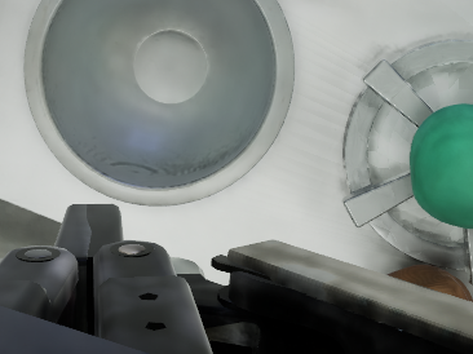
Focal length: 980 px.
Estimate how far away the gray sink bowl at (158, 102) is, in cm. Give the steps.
Real span ≈ 16.5 cm
Opposite edges: (23, 69), (294, 69)
Span in pixels = 294 - 23 = 271 px
Depth = focal length * real span / span in pixels = 980 * 16.5 / 271 = 59.7 cm
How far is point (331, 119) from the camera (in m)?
0.577
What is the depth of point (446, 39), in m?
0.562
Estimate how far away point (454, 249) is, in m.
0.557
